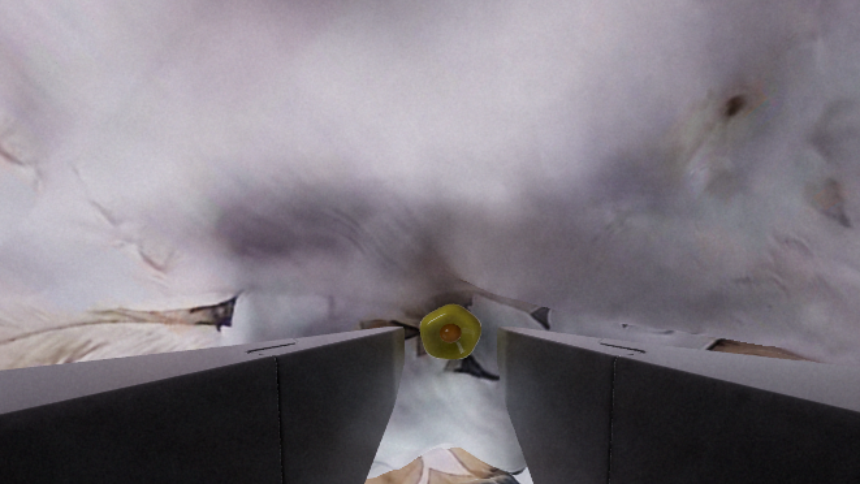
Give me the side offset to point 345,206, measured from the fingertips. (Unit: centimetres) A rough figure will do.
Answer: I'd say 3 centimetres left.
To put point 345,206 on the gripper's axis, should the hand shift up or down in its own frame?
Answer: You'd move up.
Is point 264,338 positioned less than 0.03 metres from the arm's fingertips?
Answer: No
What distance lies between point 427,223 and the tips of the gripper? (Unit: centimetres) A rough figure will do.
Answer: About 3 centimetres straight-line.
